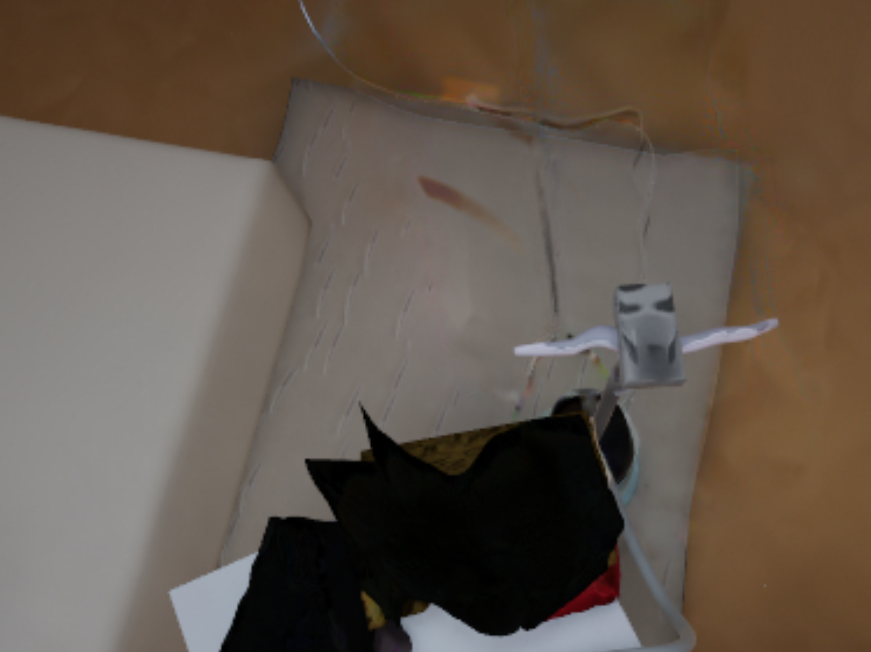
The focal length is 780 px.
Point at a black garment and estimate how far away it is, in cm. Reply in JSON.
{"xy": [522, 534], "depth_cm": 101.2}
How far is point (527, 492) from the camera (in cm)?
100.6
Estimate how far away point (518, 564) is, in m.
0.99
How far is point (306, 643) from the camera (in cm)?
104.6
